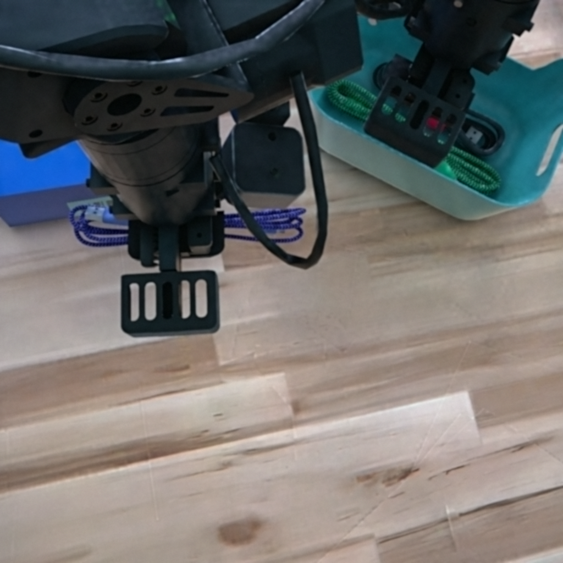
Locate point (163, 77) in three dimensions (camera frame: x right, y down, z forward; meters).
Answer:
(-0.034, -0.059, 0.188)

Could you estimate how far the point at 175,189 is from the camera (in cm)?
32.8

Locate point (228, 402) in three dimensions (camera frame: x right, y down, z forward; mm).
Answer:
(-41, 93, 499)

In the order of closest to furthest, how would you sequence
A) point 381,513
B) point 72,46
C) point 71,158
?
point 72,46, point 71,158, point 381,513

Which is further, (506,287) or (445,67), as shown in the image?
(506,287)

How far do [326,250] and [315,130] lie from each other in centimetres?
25.4

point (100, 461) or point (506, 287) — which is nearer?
point (100, 461)

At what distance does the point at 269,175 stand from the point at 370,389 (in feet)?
0.75

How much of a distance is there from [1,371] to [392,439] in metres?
0.30

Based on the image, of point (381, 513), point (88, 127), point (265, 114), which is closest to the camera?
point (88, 127)

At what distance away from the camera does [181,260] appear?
1.248 ft

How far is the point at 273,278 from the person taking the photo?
0.53 m

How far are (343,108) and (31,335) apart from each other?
31.5 cm

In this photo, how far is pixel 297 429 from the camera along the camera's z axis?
50.0cm

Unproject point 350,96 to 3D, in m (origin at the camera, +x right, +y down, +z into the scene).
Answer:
(0.060, -0.160, 0.558)

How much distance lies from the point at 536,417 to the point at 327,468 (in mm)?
177

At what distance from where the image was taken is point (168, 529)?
473 millimetres

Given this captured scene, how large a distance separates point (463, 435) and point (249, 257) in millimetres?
223

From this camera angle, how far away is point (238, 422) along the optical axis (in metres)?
0.50

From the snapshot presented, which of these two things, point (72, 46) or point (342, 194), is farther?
point (342, 194)

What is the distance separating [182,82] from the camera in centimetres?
21.9

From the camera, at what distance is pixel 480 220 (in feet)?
1.83

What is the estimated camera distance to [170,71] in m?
0.19
